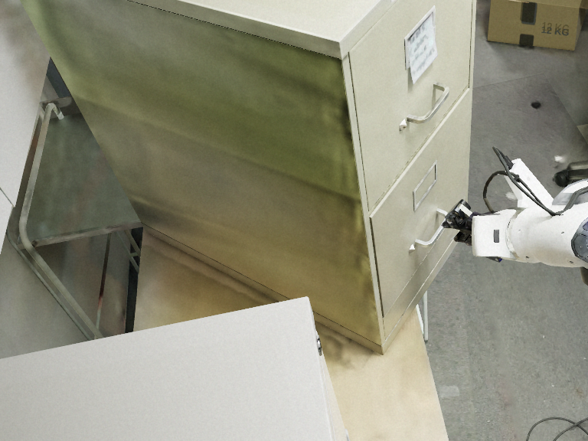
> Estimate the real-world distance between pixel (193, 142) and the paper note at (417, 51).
About 44.2 cm apart.
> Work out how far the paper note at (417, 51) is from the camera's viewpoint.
Roughly 94.7 cm from the viewpoint.
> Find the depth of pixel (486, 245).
Around 100.9 cm.
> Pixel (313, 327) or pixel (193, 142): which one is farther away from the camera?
Pixel (193, 142), I'd say.
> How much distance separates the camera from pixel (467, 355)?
Maybe 227.5 cm.
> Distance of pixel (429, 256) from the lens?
It's about 136.1 cm away.
